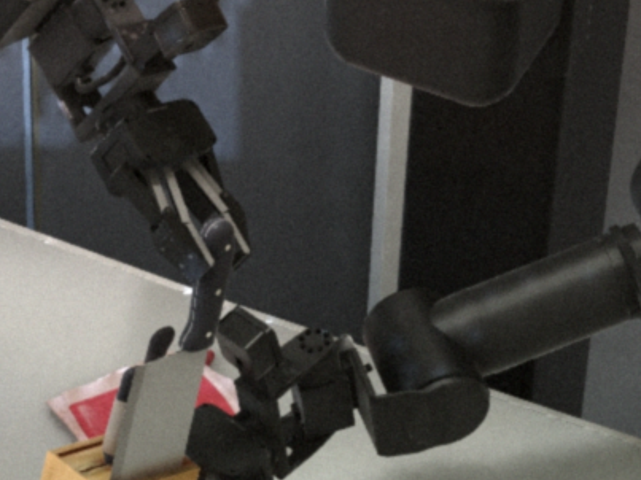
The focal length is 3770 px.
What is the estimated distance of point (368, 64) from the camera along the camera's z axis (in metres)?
3.239

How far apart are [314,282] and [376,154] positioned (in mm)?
172

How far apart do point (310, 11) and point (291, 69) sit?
72 millimetres

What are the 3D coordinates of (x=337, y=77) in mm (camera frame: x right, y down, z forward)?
(19, -173, 3988)

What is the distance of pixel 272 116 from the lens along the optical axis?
3.980 m

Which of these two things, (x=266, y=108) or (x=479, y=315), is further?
(x=266, y=108)

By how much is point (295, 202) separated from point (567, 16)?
2.762 feet

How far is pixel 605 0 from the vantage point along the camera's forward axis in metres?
3.437

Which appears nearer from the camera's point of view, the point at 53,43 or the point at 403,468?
the point at 53,43

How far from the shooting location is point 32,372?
337.1 centimetres

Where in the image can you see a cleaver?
[140, 450]

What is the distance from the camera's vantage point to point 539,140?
3441 millimetres

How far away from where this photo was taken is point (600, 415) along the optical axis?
439.3 cm

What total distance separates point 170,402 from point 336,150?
3.708 feet

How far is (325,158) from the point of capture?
405.2cm

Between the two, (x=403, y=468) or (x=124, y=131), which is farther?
(x=403, y=468)

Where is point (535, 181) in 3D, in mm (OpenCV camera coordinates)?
(198, -53, 3473)

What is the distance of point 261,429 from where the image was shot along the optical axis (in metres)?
3.087
